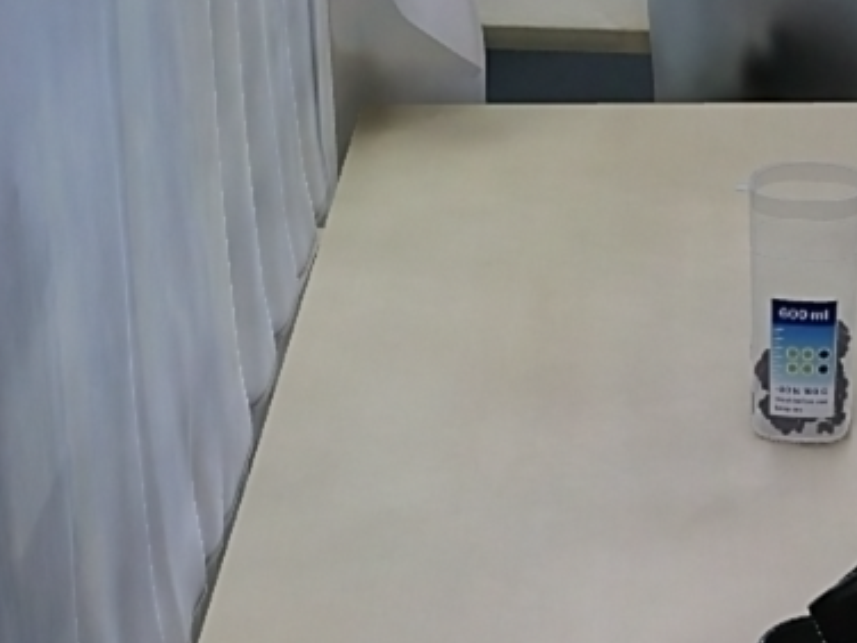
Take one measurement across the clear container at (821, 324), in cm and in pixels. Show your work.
Real size ≈ 17.8 cm
Edge pixels: (810, 161), (810, 442)
Apparent size = 442 - 161 = 281 px
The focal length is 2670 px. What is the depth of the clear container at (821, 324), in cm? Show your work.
Distance from the camera = focal length · real size / apparent size = 2670 · 17.8 / 281 = 169.1 cm
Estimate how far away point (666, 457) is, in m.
1.69
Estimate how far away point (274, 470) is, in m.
1.67
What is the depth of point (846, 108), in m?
2.31
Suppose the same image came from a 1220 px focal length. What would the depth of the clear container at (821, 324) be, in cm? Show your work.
Distance from the camera = focal length · real size / apparent size = 1220 · 17.8 / 281 = 77.3 cm
